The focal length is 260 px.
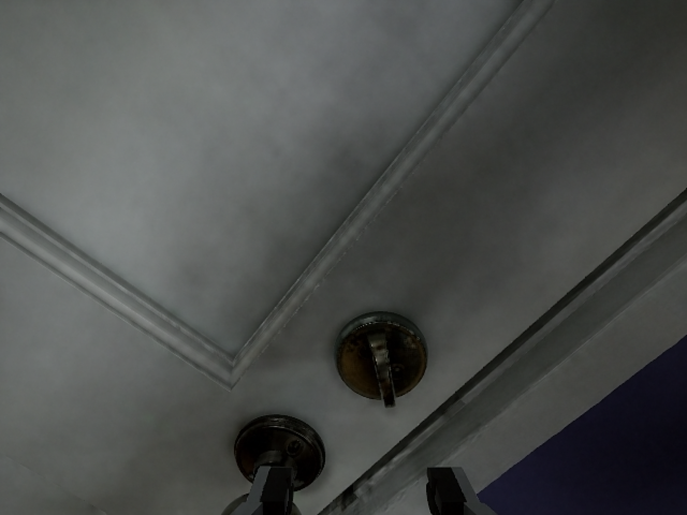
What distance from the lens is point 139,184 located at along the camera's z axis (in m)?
0.173

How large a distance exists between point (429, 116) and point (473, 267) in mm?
95

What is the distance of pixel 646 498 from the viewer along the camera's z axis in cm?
19.8

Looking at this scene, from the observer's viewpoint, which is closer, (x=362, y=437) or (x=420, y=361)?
(x=420, y=361)

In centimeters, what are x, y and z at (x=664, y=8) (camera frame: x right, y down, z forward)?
(15.4, -11.9, 12.5)

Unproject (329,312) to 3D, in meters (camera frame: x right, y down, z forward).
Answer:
(-0.009, 0.036, 0.171)

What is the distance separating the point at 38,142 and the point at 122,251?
8.4 cm

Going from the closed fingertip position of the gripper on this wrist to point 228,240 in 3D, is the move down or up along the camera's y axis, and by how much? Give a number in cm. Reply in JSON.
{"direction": "up", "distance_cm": 11.1}

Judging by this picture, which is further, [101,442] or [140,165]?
[101,442]

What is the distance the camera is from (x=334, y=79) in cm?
15.3

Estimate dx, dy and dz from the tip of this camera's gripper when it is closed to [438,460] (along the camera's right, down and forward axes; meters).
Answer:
(0.056, 0.036, 0.056)

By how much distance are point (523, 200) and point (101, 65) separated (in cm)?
26.2

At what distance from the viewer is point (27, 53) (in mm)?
157

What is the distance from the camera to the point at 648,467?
0.626 feet

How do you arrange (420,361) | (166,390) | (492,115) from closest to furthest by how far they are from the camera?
1. (492,115)
2. (420,361)
3. (166,390)

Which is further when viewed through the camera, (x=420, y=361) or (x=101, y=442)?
(x=101, y=442)

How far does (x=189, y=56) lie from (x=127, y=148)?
7.0cm

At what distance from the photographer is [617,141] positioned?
0.139 meters

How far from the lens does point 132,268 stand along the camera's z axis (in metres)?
0.188

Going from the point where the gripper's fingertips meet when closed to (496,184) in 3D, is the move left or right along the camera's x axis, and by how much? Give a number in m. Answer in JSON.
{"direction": "right", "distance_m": 0.079}

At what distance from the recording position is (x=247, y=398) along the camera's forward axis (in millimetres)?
190

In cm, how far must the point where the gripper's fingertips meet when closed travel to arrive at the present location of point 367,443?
8.8

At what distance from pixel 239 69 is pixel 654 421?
358mm

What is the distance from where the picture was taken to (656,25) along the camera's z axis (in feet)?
0.414

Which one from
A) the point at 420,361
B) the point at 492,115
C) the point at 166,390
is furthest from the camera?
the point at 166,390

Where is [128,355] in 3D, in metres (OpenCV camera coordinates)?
(-0.153, 0.070, 0.186)

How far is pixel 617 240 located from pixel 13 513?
0.560 meters
